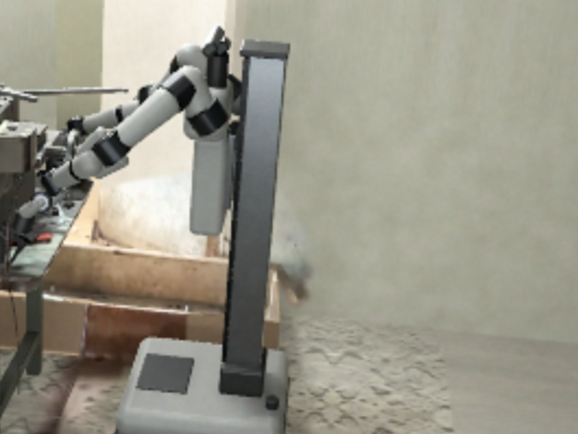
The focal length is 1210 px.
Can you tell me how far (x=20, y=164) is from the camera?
309.9cm

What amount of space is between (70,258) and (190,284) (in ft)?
1.472

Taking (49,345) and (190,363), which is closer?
(190,363)

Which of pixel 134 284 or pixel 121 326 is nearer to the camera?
pixel 121 326

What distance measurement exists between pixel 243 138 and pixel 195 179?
172 mm

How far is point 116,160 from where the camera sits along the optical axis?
2987 mm

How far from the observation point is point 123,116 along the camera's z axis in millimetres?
3633

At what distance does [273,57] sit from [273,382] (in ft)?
3.351

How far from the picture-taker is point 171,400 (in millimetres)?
3480

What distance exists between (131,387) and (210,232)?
55.5cm

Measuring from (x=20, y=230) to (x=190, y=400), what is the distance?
0.713 metres

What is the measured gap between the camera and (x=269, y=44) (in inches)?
126.51

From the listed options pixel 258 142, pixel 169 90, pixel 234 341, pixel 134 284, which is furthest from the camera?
pixel 134 284

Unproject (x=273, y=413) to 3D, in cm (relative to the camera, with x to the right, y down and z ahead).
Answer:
(-4.4, 56.0, 347.1)

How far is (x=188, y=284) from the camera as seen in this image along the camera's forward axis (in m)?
4.428

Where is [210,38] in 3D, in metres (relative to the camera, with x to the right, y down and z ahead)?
(-0.205, -0.468, 3.154)

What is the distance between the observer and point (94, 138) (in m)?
3.001

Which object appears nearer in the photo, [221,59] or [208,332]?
[221,59]

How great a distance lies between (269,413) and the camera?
136.45 inches

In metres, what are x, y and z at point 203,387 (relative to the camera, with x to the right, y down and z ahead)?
(-0.250, 0.500, 3.561)

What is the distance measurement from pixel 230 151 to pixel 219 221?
0.200m

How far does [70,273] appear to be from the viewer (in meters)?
4.416

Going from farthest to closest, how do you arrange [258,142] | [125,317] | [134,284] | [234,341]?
1. [134,284]
2. [125,317]
3. [234,341]
4. [258,142]
